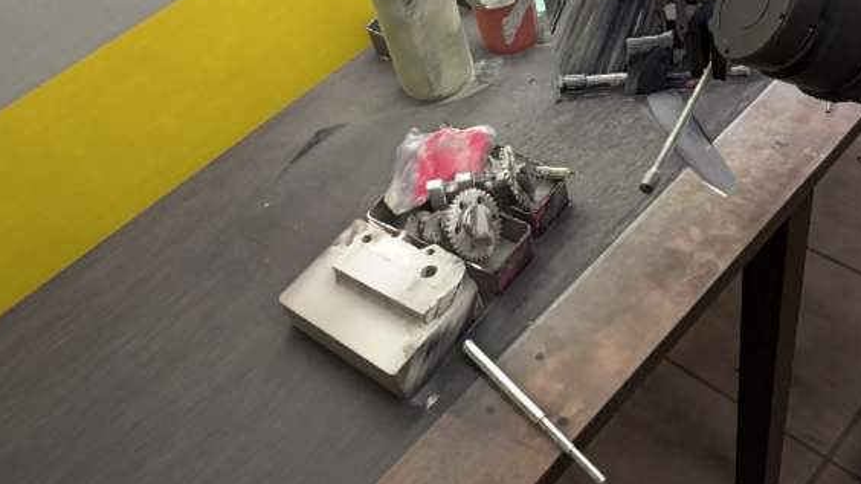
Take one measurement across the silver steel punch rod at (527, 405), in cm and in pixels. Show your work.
True size ~ 17.2 cm
Opposite edges: (464, 342), (605, 483)
Apparent size = sqrt((605 - 464)**2 + (483 - 342)**2) = 199 px
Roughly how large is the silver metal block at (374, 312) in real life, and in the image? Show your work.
True size ~ 13.6 cm
Opposite edges: (337, 355), (434, 244)
Apparent size = sqrt((434 - 337)**2 + (355 - 244)**2) = 147 px
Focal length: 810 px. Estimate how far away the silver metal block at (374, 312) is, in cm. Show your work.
Depth = focal length * true size / apparent size = 810 * 13.6 / 147 = 74.9 cm
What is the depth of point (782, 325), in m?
1.141
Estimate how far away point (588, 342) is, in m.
0.707
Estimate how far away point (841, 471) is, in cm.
155.9
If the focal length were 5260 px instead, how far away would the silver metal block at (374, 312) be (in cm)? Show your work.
Depth = focal length * true size / apparent size = 5260 * 13.6 / 147 = 486.6 cm
